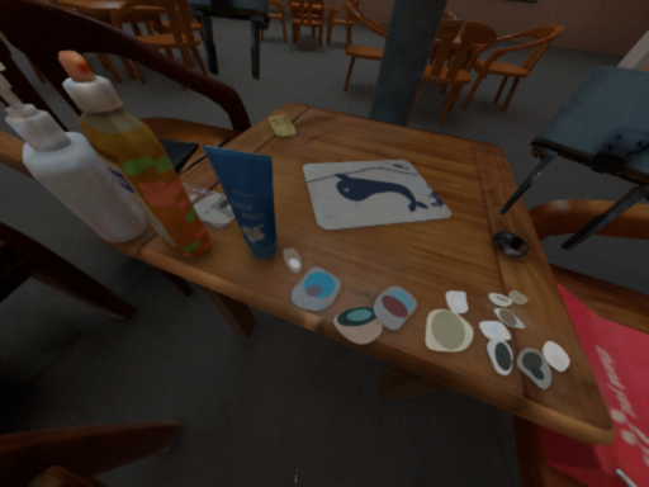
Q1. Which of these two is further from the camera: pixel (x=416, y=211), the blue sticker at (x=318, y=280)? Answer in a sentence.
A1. That would be pixel (x=416, y=211).

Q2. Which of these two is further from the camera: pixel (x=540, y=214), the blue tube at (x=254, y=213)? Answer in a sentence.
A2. That would be pixel (x=540, y=214).

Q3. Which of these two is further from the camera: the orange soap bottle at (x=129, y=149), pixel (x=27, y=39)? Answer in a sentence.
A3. That would be pixel (x=27, y=39).

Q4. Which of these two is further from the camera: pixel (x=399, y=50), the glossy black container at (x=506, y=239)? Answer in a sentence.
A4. That would be pixel (x=399, y=50).

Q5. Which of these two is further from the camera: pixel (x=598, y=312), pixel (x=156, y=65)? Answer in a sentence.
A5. That would be pixel (x=156, y=65).

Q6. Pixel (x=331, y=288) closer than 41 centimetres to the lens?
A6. yes

